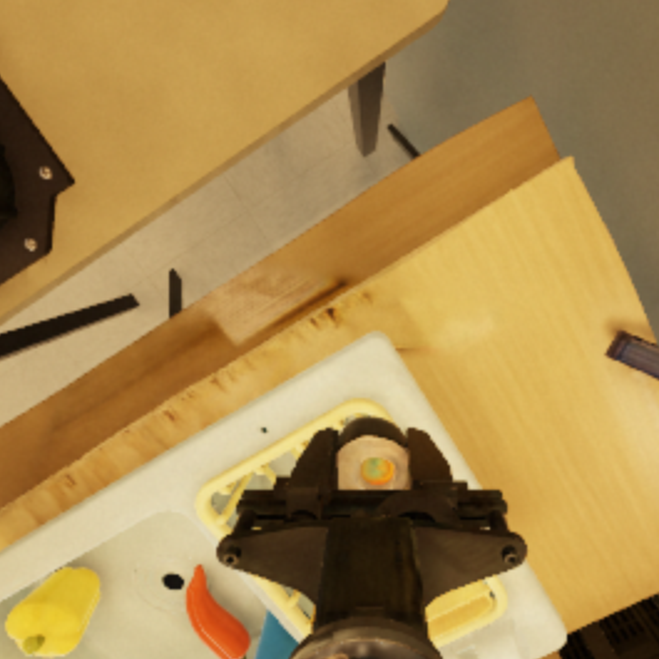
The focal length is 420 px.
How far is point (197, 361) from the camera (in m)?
0.336
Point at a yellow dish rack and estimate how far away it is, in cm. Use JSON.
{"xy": [336, 419], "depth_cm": 23.8}
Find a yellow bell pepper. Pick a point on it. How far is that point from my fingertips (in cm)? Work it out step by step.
Where the fingertips would meet: at (372, 450), depth ≈ 20.0 cm
Yellow bell pepper: at (31, 622), depth ≈ 29.8 cm
Forward = object depth - fingertip depth = 29.8 - 20.0 = 9.8 cm
Right of the fingertips ≈ -24.1 cm
Down from the fingertips ≈ 14.8 cm
Total distance = sqrt(forward^2 + right^2 + down^2) = sqrt(9.8^2 + (-24.1)^2 + 14.8^2) = 29.9 cm
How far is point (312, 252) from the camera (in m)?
0.314
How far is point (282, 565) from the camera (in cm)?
14.0
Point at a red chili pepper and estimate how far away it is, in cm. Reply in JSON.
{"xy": [232, 645], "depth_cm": 33.2}
